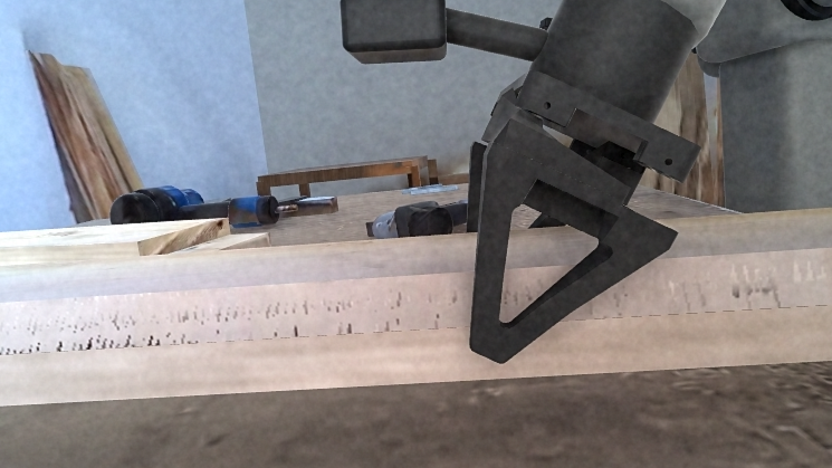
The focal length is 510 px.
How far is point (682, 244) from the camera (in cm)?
20.9
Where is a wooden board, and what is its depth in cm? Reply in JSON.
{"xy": [223, 370], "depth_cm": 20.2}
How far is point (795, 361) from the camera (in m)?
0.192
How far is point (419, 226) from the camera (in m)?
0.637
